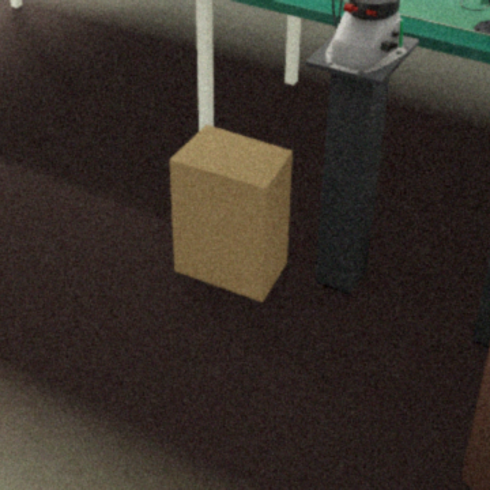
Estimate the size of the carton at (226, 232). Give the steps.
True span ~ 44.6 cm
Opposite edges: (224, 288), (232, 133)
Span in the image = sqrt((232 - 224)**2 + (288 - 133)**2) = 155 px
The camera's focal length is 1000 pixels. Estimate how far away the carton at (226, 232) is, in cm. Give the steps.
Depth = focal length * true span / span in the image = 1000 * 44.6 / 155 = 287.7 cm
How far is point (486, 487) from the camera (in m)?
2.251
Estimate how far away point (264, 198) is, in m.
2.592
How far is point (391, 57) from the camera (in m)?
2.378
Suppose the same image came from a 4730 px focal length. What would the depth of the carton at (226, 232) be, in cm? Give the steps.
Depth = focal length * true span / span in the image = 4730 * 44.6 / 155 = 1361.0 cm
